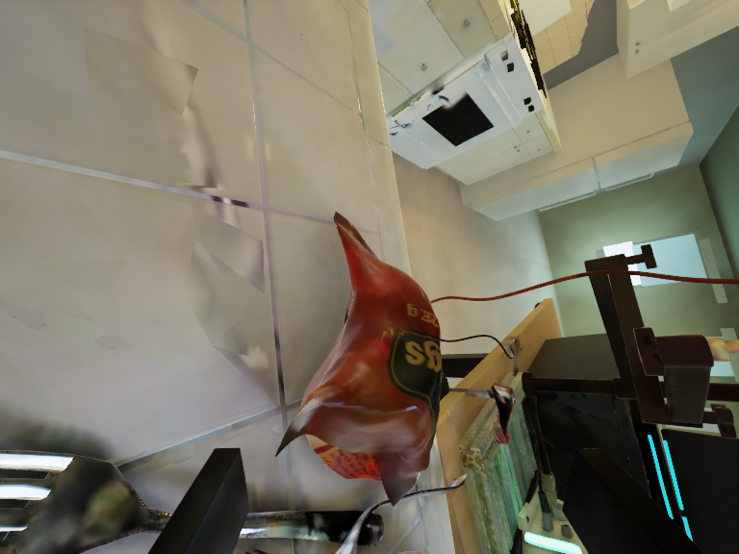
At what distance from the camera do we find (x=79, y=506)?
91mm

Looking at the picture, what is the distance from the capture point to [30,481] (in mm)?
84

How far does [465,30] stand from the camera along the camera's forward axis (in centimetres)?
128.0

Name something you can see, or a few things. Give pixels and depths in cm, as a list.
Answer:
- silver utensil [350, 546]: 15.1 cm
- red snack bag [394, 388]: 10.9 cm

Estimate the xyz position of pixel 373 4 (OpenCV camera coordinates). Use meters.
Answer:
(0.017, -1.059, 1.121)

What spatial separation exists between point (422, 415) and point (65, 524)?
119 mm

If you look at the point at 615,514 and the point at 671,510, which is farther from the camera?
the point at 671,510

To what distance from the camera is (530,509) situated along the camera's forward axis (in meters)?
0.514

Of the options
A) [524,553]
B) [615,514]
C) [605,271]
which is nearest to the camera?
[615,514]

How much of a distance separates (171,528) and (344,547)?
0.140 meters

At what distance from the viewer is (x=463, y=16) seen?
121.9 centimetres

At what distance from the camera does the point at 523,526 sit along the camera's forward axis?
47.9 cm

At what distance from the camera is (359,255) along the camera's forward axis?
6.63 inches

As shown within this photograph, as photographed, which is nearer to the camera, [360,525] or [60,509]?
[60,509]

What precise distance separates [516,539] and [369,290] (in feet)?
1.865

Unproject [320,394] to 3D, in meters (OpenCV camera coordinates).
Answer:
(-0.015, 0.037, 0.091)

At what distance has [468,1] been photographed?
1.160 m

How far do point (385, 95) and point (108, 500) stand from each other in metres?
1.850
